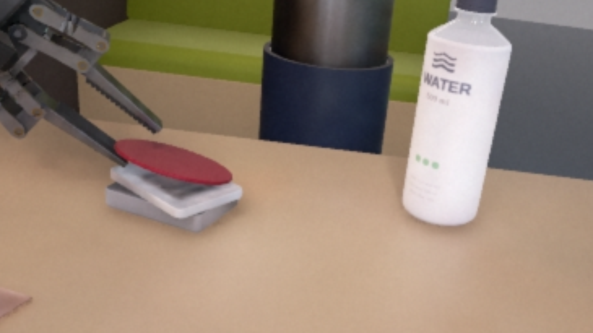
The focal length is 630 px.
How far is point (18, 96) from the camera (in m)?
0.435
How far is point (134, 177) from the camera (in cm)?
48.7
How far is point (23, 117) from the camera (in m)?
0.446
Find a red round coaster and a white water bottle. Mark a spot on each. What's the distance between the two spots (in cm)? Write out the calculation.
Red round coaster: pixel (210, 174), depth ≈ 48.9 cm
White water bottle: pixel (470, 112), depth ≈ 48.5 cm
Offset in the image plane ≈ 20.8 cm
Depth offset = 48.9 − 48.5 = 0.4 cm
Distance = √(offset in the image plane² + depth offset²) = √(20.8² + 0.4²) = 20.8 cm
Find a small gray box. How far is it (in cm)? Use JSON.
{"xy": [138, 205], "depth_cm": 47.7}
